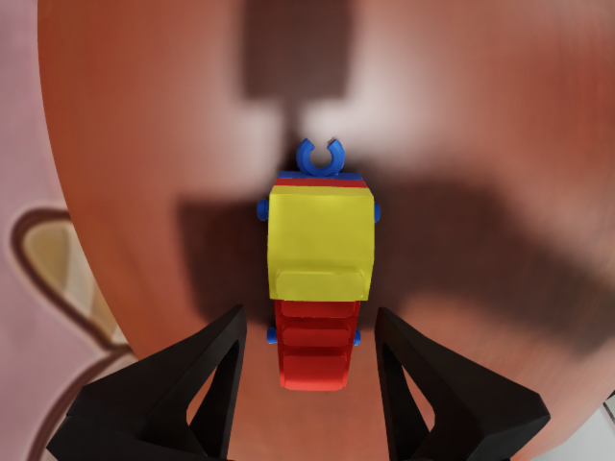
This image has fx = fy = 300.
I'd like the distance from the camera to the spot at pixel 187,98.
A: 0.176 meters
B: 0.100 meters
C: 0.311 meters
B
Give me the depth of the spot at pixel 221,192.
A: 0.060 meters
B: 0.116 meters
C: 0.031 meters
B
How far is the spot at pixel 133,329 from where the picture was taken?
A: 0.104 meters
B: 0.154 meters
B
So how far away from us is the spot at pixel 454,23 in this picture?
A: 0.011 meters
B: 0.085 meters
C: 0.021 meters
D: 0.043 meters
B
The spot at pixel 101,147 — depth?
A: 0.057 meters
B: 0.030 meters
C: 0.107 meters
C
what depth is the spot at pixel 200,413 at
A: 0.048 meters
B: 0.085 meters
B
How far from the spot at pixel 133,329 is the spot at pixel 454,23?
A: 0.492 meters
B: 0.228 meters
B
